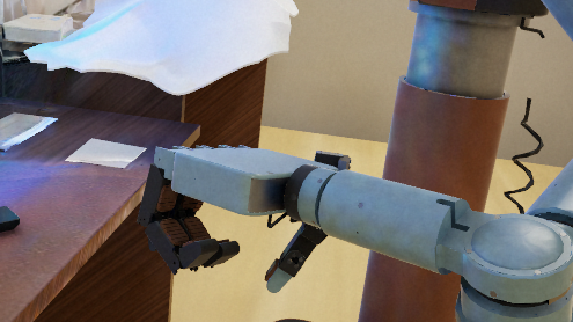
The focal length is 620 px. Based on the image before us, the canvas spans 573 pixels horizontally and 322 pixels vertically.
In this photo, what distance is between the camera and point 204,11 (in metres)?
1.085

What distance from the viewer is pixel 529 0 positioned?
2.439 ft

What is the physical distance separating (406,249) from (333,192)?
6.3 centimetres

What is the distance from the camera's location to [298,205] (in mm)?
436

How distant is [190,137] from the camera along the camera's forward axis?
4.103 feet

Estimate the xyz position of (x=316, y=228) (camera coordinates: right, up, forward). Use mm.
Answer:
(25, -57, 528)

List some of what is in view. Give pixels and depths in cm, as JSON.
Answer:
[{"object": "white cloth", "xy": [192, 7], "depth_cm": 108.4}]

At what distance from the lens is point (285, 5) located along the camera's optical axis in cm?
131.9

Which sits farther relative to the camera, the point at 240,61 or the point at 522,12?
the point at 240,61

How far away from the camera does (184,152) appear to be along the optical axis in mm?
470

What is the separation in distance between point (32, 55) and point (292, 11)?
0.550m

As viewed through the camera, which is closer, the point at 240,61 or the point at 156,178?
the point at 156,178

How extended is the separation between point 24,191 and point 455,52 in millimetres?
635

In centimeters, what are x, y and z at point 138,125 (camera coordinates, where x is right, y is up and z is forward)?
(-30.3, 7.2, 127.1)

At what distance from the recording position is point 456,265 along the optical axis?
36.4 centimetres

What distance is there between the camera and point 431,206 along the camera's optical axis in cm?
37.6

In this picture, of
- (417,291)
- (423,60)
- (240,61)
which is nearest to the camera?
(423,60)

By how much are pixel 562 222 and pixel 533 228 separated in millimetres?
64
